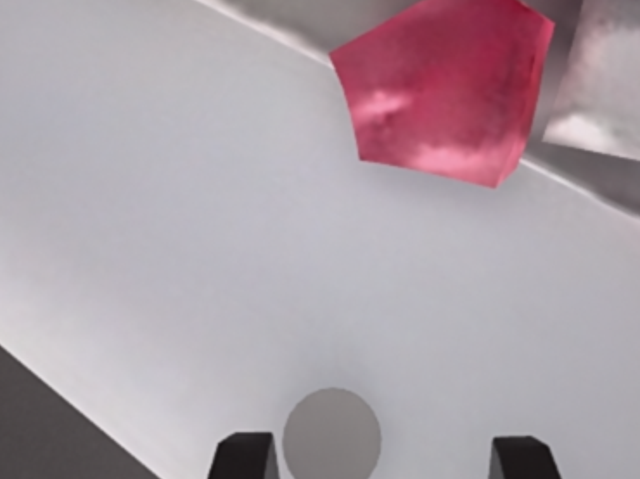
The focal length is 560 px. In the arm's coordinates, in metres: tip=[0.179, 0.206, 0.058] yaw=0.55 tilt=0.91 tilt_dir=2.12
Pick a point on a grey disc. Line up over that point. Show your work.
Grey disc: pixel (331, 460)
Spot straight below the gripper: (376, 466)
Gap right in the picture: about -0.011 m
Gap up in the picture: about 0.002 m
Picture right, in the arm's axes = (cos(yaw), sin(yaw)) = (cos(0.55), sin(0.55)) = (0.853, 0.523)
Picture up, in the arm's axes = (-sin(yaw), cos(yaw)) = (-0.523, 0.853)
Move = gap right * picture right + gap up * picture up = -0.011 * (0.853, 0.523) + 0.002 * (-0.523, 0.853) = (-0.010, -0.004) m
Goal = tip + move = (0.179, 0.206) + (-0.010, -0.004) = (0.169, 0.202) m
Length of the move = sqrt((-0.010)^2 + (-0.004)^2) = 0.011 m
Lined up to begin with (within 0.02 m)? 0.011 < 0.02, so yes
